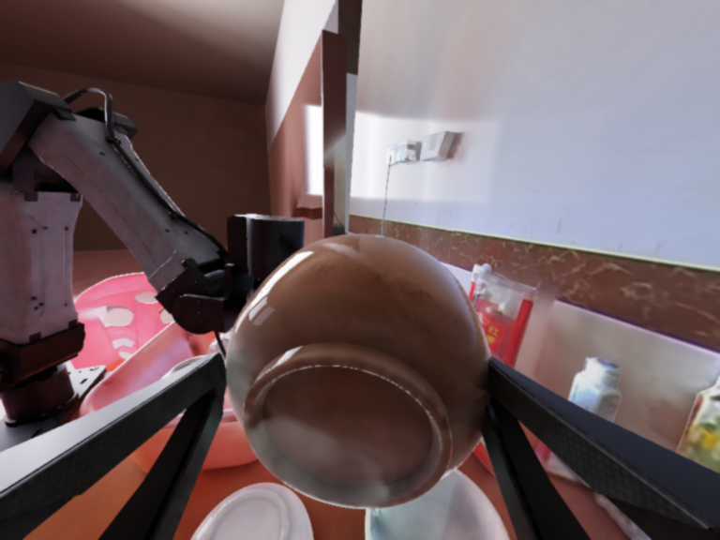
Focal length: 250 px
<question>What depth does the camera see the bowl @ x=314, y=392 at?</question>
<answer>Maybe 81 mm.</answer>
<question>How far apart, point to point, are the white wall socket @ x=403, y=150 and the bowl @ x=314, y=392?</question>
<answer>Best guess: 840 mm.</answer>
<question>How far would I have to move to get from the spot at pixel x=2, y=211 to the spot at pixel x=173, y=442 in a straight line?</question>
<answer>Straight line: 393 mm.</answer>
